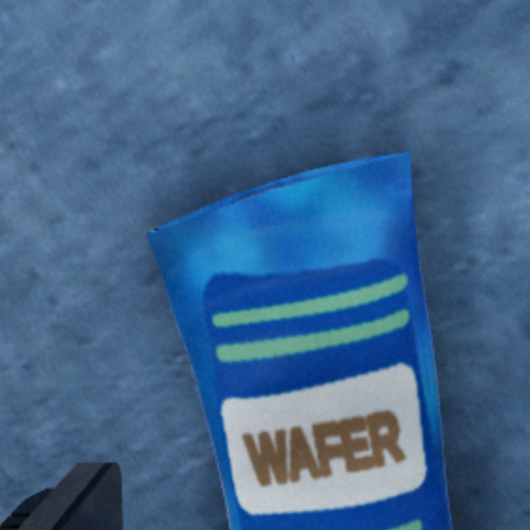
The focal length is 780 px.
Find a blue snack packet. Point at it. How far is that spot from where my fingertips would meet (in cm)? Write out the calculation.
Where the fingertips would meet: at (333, 506), depth ≈ 14.9 cm
Blue snack packet: at (332, 469), depth ≈ 18.0 cm
Forward = object depth − fingertip depth = 18.0 − 14.9 = 3.1 cm
Right of the fingertips ≈ 0.0 cm
Down from the fingertips ≈ 0.1 cm
Distance = √(forward² + right² + down²) = √(3.1² + 0.0² + 0.1²) = 3.1 cm
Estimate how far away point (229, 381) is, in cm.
17.9
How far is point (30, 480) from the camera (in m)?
0.211
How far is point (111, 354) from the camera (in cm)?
20.5
